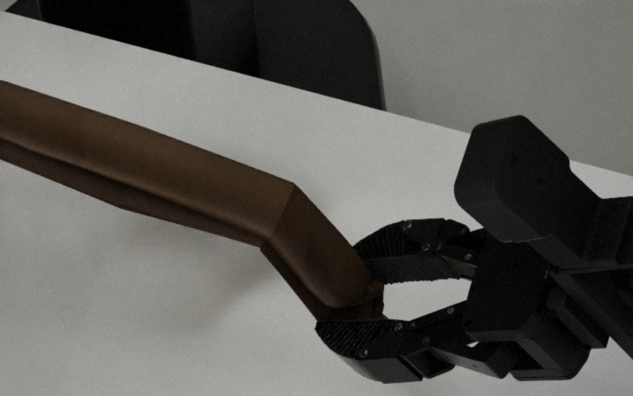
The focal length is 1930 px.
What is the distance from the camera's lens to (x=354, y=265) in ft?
3.62

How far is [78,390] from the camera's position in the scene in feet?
4.26

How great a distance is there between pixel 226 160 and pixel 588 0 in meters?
1.35

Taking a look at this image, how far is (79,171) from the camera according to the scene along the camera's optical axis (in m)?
1.07

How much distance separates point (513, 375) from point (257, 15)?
1015 millimetres

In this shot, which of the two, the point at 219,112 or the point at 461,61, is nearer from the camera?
the point at 219,112

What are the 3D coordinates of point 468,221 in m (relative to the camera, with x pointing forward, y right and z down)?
(1.356, 0.107, 0.017)

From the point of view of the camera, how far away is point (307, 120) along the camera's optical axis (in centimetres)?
139.9

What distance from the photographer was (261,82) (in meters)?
1.42

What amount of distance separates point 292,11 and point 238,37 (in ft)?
0.61

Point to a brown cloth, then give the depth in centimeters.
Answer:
[45,131], 106.6 centimeters

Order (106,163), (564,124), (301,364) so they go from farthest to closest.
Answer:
(564,124) → (301,364) → (106,163)

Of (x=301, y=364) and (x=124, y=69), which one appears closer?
(x=301, y=364)

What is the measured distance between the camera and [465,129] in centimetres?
225.6

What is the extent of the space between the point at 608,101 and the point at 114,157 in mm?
1295

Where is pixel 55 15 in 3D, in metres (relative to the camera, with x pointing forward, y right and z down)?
(1.696, -0.230, -0.161)

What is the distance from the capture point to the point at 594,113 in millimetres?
2264

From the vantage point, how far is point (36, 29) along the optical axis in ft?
4.73
